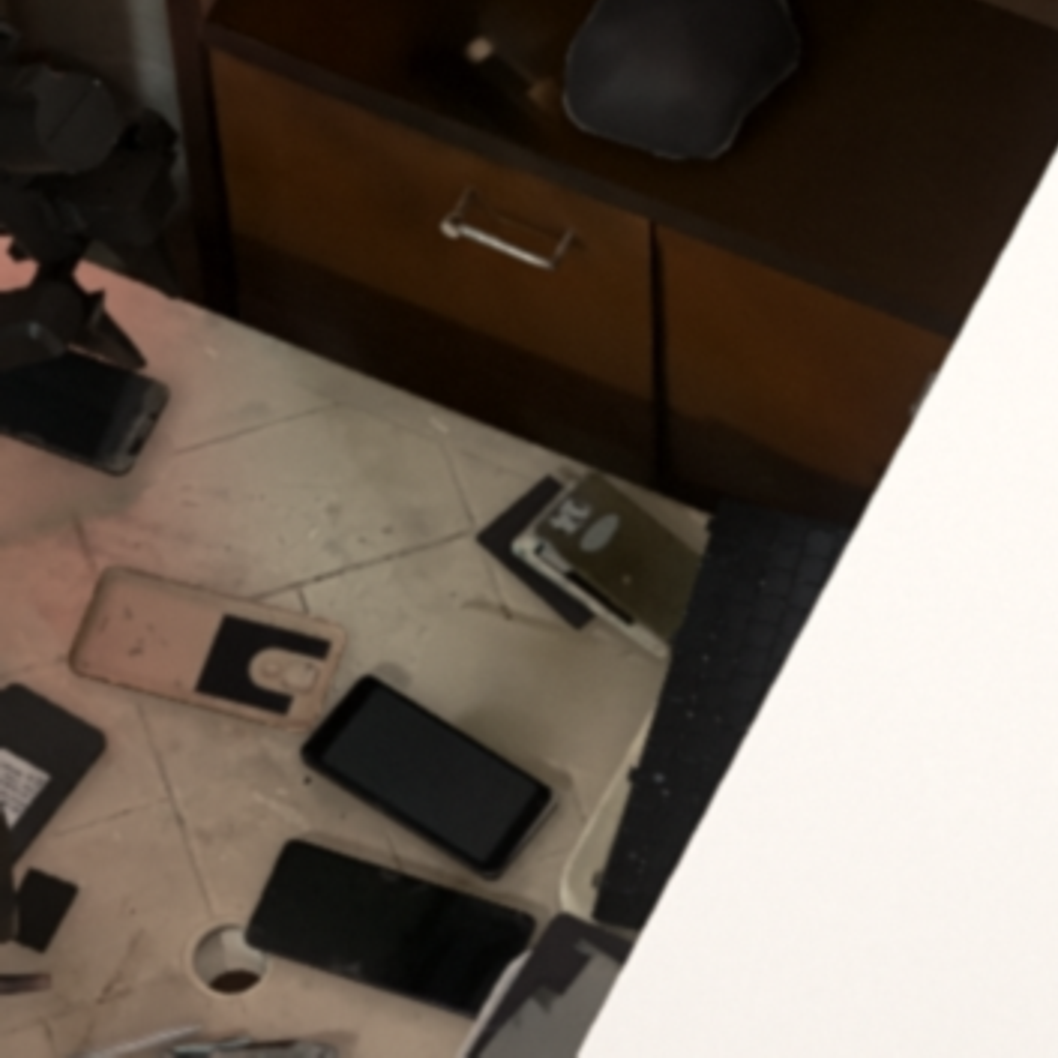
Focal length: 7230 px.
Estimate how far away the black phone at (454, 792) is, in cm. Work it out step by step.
Real size ≈ 15.2 cm
Opposite edges: (329, 713), (530, 841)
Apparent size = sqrt((530 - 329)^2 + (841 - 713)^2) = 238 px
Depth = focal length * real size / apparent size = 7230 * 15.2 / 238 = 461.7 cm
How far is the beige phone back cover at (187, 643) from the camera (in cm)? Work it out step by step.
Real size ≈ 16.2 cm
Opposite edges: (84, 615), (332, 682)
Apparent size = sqrt((332 - 84)^2 + (682 - 615)^2) = 257 px
Depth = focal length * real size / apparent size = 7230 * 16.2 / 257 = 455.7 cm
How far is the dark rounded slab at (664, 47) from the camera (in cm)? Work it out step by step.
Real size ≈ 11.7 cm
Opposite edges: (593, 12), (764, 97)
Apparent size = sqrt((764 - 593)^2 + (97 - 12)^2) = 191 px
Depth = focal length * real size / apparent size = 7230 * 11.7 / 191 = 442.9 cm
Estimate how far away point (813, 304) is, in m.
4.440
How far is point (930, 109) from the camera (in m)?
4.461
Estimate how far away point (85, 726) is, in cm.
441.9
